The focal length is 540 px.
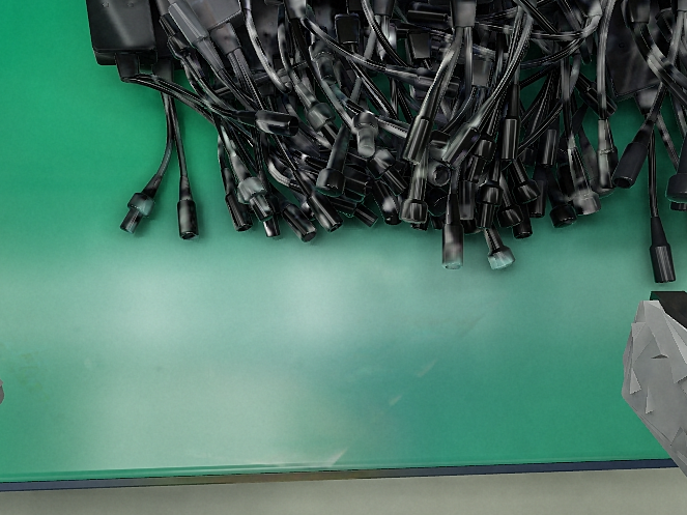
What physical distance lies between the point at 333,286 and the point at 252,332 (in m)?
0.056

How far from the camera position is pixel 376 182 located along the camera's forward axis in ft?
0.994

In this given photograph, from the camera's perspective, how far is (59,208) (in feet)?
1.130

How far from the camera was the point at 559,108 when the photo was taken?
0.306 meters

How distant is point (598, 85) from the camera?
29.7cm

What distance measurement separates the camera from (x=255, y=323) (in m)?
0.329

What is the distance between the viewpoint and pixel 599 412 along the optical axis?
1.036 ft

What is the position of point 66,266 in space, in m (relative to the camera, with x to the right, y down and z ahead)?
(-0.169, 0.006, 0.337)

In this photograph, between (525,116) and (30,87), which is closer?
(525,116)

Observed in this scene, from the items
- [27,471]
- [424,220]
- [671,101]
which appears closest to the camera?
[424,220]

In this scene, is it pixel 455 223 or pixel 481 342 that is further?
pixel 481 342

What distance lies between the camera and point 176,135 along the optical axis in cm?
34.7

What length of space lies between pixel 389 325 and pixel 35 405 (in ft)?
0.697

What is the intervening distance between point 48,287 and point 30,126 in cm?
10.6

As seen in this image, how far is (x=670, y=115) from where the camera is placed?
1.154 feet

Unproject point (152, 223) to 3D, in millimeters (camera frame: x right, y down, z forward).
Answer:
(-119, -21, 342)

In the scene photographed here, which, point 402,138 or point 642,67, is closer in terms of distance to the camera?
point 402,138

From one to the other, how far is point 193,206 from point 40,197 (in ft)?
0.326

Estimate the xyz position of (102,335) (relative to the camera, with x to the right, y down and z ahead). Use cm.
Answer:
(-14.5, 4.7, 32.9)

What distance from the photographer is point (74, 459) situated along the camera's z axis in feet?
1.033

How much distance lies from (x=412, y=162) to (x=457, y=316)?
0.105 metres

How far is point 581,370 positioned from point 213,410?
219mm

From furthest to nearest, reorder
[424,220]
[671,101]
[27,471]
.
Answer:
[671,101] → [27,471] → [424,220]
